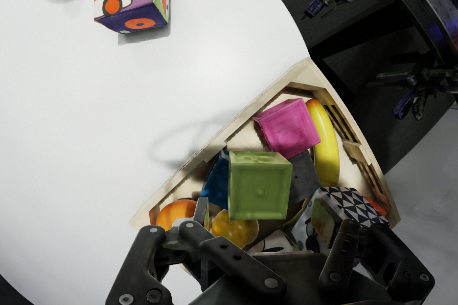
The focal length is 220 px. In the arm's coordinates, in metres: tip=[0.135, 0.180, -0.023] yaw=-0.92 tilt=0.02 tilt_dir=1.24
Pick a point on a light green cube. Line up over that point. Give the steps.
Light green cube: pixel (255, 174)
Going straight down, the gripper lands at: (254, 190)
Gap right in the image ~ -0.001 m
Gap up in the image ~ 0.016 m
Image right, in the arm's axes = (cos(yaw), sin(yaw)) = (cos(-0.92), sin(-0.92)) = (0.606, -0.796)
Image up, in the arm's axes = (-sin(yaw), cos(yaw)) = (0.796, 0.606)
Move = gap right * image right + gap up * image up = -0.001 * (0.606, -0.796) + 0.016 * (0.796, 0.606) = (0.012, 0.010) m
Target = tip + move = (0.135, 0.180) + (0.012, 0.010) = (0.147, 0.190) m
Length of the move = sqrt(0.012**2 + 0.010**2) = 0.016 m
Already lined up (within 0.02 m)? 0.016 < 0.02, so yes
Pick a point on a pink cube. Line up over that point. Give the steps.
Pink cube: pixel (290, 135)
Going straight down, the gripper lands at: (254, 190)
Gap right in the image ~ 0.044 m
Gap up in the image ~ 0.044 m
Image right, in the arm's axes = (cos(yaw), sin(yaw)) = (cos(-0.92), sin(-0.92)) = (0.606, -0.796)
Image up, in the arm's axes = (-sin(yaw), cos(yaw)) = (0.796, 0.606)
Move = gap right * image right + gap up * image up = 0.044 * (0.606, -0.796) + 0.044 * (0.796, 0.606) = (0.062, -0.008) m
Target = tip + move = (0.135, 0.180) + (0.062, -0.008) = (0.197, 0.172) m
Length of the move = sqrt(0.062**2 + (-0.008)**2) = 0.063 m
Already lined up (within 0.02 m)? 0.063 >= 0.02, so no
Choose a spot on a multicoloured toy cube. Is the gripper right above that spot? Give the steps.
Multicoloured toy cube: pixel (141, 1)
Going straight down, the gripper lands at: (254, 190)
Gap right in the image ~ -0.108 m
Gap up in the image ~ 0.190 m
Image right, in the arm's axes = (cos(yaw), sin(yaw)) = (cos(-0.92), sin(-0.92)) = (0.606, -0.796)
Image up, in the arm's axes = (-sin(yaw), cos(yaw)) = (0.796, 0.606)
Move = gap right * image right + gap up * image up = -0.108 * (0.606, -0.796) + 0.190 * (0.796, 0.606) = (0.086, 0.201) m
Target = tip + move = (0.135, 0.180) + (0.086, 0.201) = (0.221, 0.381) m
Length of the move = sqrt(0.086**2 + 0.201**2) = 0.219 m
Lined up (within 0.02 m)? 0.219 >= 0.02, so no
